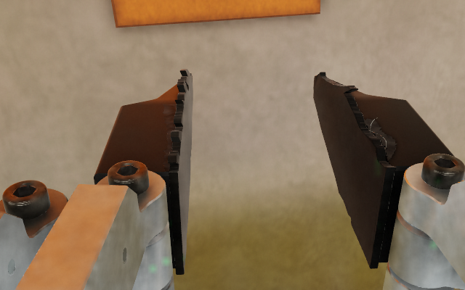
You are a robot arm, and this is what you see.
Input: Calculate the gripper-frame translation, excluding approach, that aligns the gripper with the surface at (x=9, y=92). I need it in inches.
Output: Move the gripper 4.5 in left and 2.0 in down.
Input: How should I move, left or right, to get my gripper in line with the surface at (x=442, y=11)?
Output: Going by the photo, right.
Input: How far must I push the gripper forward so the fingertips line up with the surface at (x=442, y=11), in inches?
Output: I'd say 7.3 in.
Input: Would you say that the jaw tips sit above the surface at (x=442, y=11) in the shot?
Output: No.
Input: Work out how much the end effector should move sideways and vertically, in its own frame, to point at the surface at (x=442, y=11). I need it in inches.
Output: The sideways and vertical offset from the gripper's axis to the surface at (x=442, y=11) is 5.2 in right and 1.1 in down.
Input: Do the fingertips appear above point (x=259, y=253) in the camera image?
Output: Yes.
